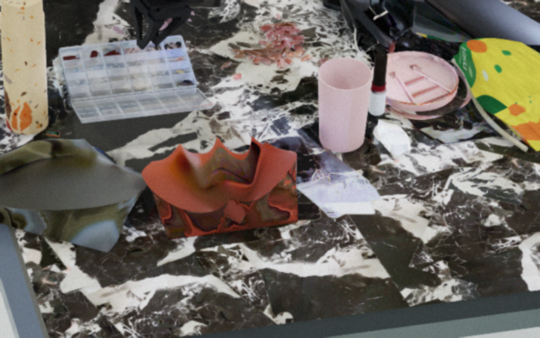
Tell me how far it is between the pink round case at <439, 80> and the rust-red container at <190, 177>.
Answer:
0.48m
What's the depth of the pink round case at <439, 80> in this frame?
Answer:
3.14m
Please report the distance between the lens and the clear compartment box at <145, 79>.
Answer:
3.11m
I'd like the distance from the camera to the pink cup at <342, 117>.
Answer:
2.96m
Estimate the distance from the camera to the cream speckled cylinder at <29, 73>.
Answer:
2.94m
